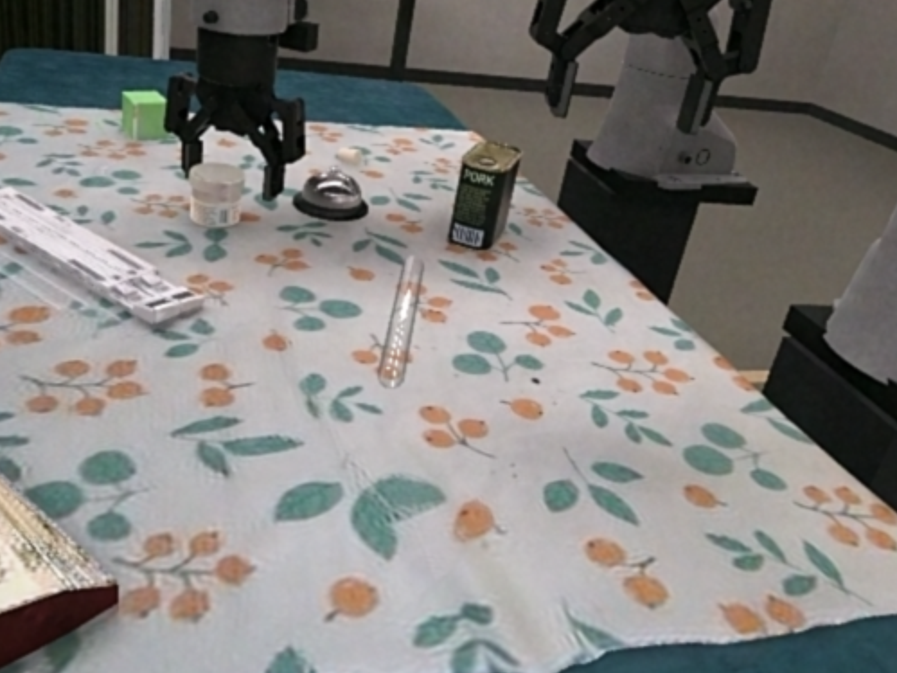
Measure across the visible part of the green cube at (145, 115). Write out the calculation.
Physical size ≈ 6.4 cm
Edges: (145, 91), (145, 140)
Size in pixels = 140 - 91 = 49 px
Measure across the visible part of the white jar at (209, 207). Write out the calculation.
Physical size ≈ 4.9 cm
Edges: (190, 207), (240, 207)
Size in pixels = 240 - 190 = 50 px
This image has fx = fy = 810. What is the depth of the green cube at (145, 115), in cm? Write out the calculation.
Depth = focal length · physical size / size in pixels = 810 · 6.4 / 49 = 105.8 cm
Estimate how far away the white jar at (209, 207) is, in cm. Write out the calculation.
Depth = focal length · physical size / size in pixels = 810 · 4.9 / 50 = 79.4 cm
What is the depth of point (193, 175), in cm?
78.3
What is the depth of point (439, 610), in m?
0.416
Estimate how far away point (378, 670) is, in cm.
37.9
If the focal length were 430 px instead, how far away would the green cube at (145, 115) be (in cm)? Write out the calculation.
Depth = focal length · physical size / size in pixels = 430 · 6.4 / 49 = 56.2 cm
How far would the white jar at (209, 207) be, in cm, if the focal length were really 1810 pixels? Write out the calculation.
Depth = focal length · physical size / size in pixels = 1810 · 4.9 / 50 = 177.4 cm
